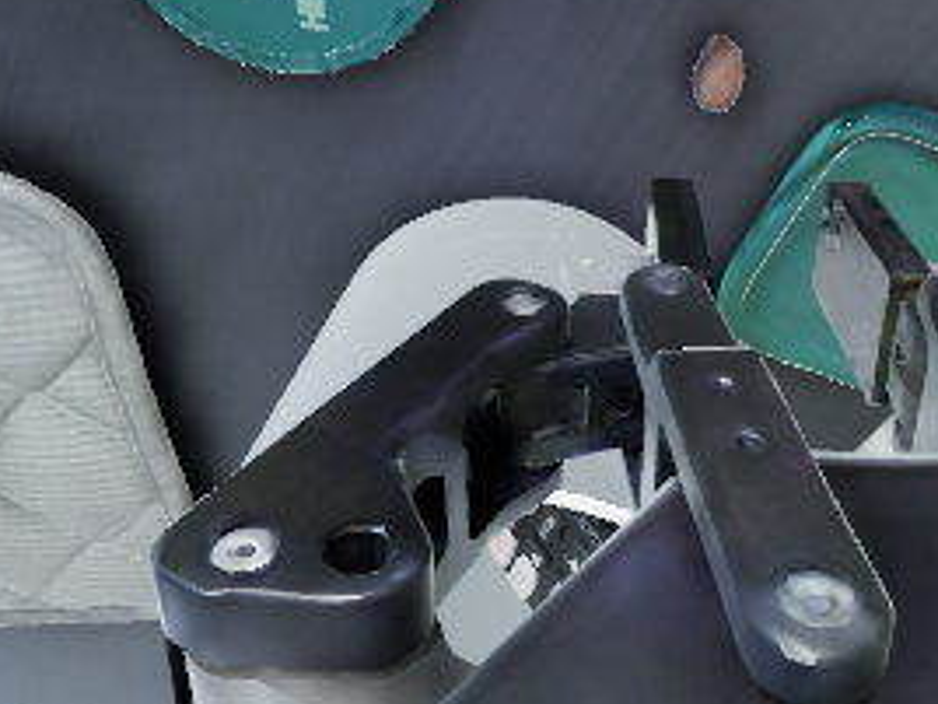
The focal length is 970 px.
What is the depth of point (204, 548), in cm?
8.2
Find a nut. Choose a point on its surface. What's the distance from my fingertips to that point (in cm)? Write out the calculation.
Where the fingertips would meet: at (753, 232), depth: about 17.2 cm
Nut: at (719, 68), depth: about 25.1 cm
Forward = object depth - fingertip depth = 25.1 - 17.2 = 7.9 cm
Right of the fingertips: about 0.6 cm
Down from the fingertips: about -4.2 cm
Total distance = sqrt(forward^2 + right^2 + down^2) = sqrt(7.9^2 + 0.6^2 + (-4.2)^2) = 9.0 cm
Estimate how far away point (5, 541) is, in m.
0.349
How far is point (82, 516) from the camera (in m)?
0.341
